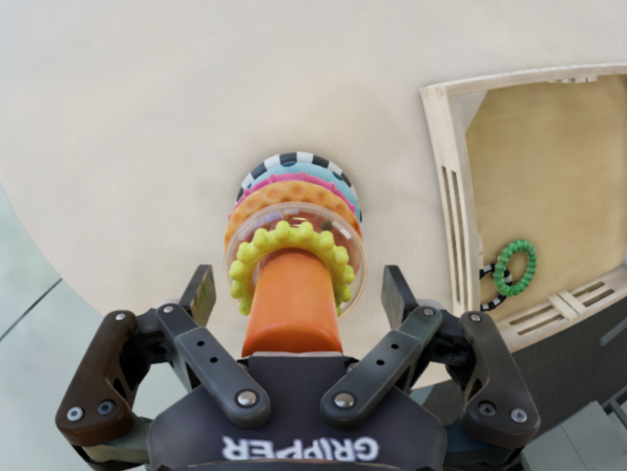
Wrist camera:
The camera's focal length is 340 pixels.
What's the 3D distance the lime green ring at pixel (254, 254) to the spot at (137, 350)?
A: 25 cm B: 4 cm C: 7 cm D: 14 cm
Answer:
C
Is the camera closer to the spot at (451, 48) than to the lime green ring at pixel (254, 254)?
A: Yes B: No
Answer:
B
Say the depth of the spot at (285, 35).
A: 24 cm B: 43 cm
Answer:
A
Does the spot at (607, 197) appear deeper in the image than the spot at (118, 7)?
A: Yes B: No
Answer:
A
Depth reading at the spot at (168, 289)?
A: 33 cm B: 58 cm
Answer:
A
